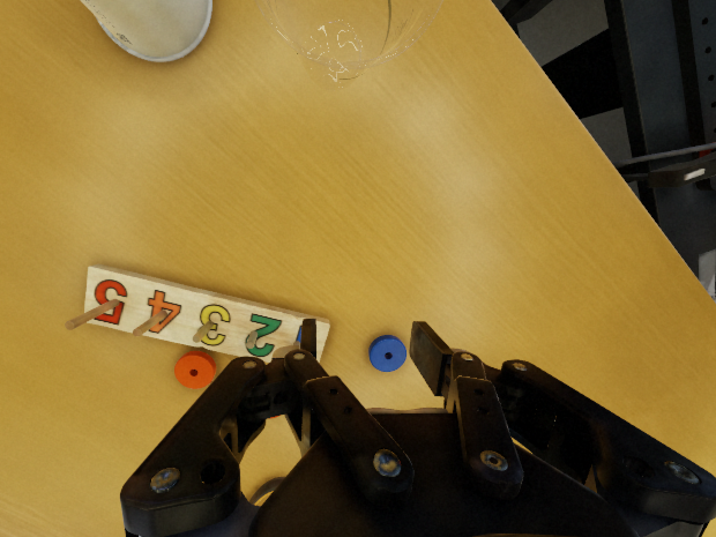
Tell me which of the blue ring located at column 387, row 364 and the wooden number peg board located at column 187, row 306 is more distant from the lens.
the blue ring

Using depth, how far is the orange ring located at column 185, row 374 from the blue ring located at column 387, row 364? Roughly is fine.
0.20 m

Next, the distance between the wooden number peg board located at column 187, row 306 and the spot at column 496, row 288. Roughly is fine.
0.29 m

What distance is there between the spot at column 485, row 461 and the spot at column 610, row 388? Roughly is fine.
0.39 m

If you measured from the camera, how much farther would the spot at column 691, row 411 be than the orange ring located at column 185, row 374? Roughly is fine.
0.12 m

Say which is more distant from the camera: the spot at column 67, row 332 or the spot at column 642, row 181.
the spot at column 642, row 181

Quick one: depth of the spot at column 485, row 461? Roughly is fine.
0.07 m

please estimate depth for the spot at column 496, row 288
Roughly is fine.
0.31 m

